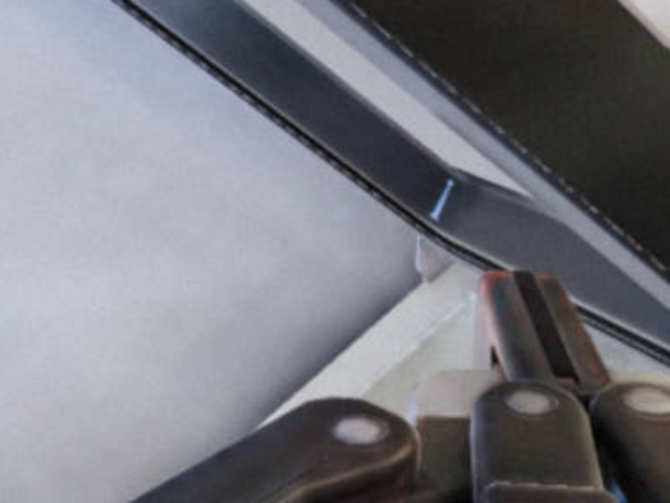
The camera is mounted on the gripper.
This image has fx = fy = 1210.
Which of the spot at pixel 240,407 and the spot at pixel 326,96 is at the front, depth-wise? Reply in plain English. the spot at pixel 326,96
Which of the spot at pixel 178,251 and the spot at pixel 528,365 is at the front, depth-wise? Reply in plain English. the spot at pixel 528,365
Which of the spot at pixel 240,383 and the spot at pixel 393,486 is at the front, depth-wise? Reply in plain English. the spot at pixel 393,486
What is the distance between the camera and the spot at pixel 135,182? Round it. Reply in plain English. 50 centimeters, roughly.
